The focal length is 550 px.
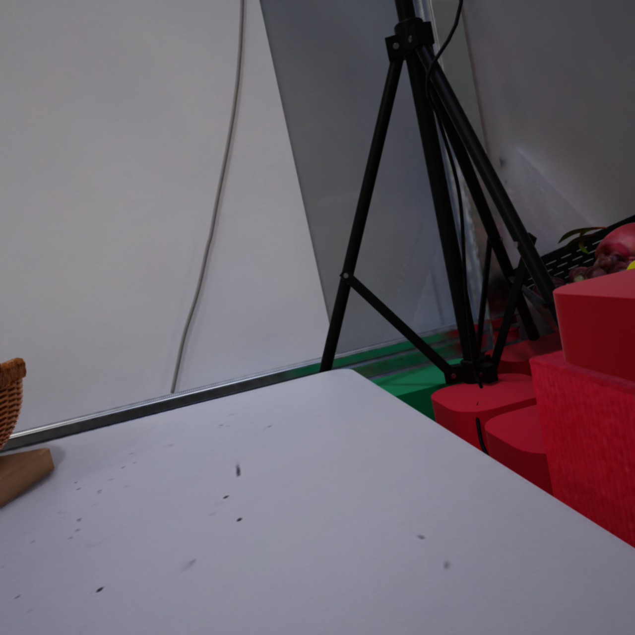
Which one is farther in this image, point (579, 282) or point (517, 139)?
point (517, 139)

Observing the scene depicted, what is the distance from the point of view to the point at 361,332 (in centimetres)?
96.4

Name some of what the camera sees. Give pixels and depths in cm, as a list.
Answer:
- black stand (481,369): 72.4 cm

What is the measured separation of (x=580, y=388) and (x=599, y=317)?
56 millimetres

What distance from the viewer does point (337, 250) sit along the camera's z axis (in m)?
0.947

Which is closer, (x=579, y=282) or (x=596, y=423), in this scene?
(x=596, y=423)

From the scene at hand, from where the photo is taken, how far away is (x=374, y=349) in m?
0.884

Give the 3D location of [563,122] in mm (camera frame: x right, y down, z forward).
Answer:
(423, -335, 955)

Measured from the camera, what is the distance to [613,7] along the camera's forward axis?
95.5 centimetres

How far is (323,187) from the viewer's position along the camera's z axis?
936 millimetres

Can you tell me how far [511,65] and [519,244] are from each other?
1.618 feet

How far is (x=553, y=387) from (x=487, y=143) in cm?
61.7

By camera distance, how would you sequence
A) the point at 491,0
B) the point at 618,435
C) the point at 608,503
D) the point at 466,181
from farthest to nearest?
the point at 491,0, the point at 466,181, the point at 608,503, the point at 618,435

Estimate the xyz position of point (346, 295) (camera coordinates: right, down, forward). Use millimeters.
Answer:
(40, -30, 769)

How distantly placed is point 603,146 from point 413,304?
43.1 centimetres

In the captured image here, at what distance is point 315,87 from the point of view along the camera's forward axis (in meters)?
0.922

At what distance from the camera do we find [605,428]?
1.246 feet

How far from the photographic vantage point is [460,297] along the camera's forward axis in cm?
73.5
